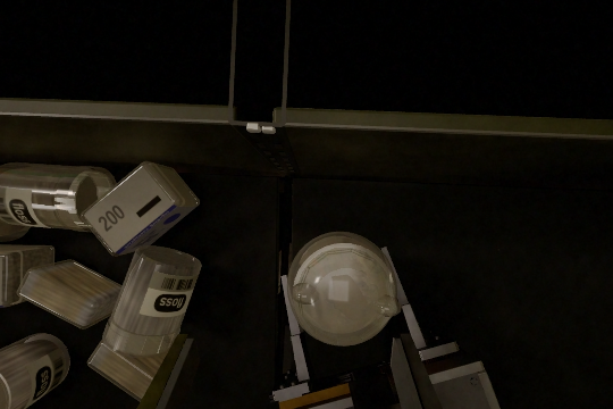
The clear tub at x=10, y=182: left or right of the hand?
Left.
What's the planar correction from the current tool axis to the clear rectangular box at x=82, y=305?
Left by 196 mm, down by 90 mm.
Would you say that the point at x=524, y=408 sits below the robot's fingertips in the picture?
Yep.
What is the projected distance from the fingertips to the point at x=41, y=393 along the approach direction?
Approximately 92 mm.
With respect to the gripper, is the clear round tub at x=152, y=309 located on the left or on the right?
Left.
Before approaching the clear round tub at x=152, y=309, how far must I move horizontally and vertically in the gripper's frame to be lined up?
Left by 129 mm, down by 86 mm.
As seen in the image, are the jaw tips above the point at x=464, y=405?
Yep.
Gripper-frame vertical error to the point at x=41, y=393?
Down by 178 mm.
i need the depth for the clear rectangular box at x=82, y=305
Approximately 267 mm.
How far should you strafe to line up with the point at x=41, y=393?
Left by 248 mm.
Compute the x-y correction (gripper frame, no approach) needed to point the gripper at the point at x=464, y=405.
Right by 104 mm, down by 90 mm.
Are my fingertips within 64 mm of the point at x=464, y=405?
Nope.
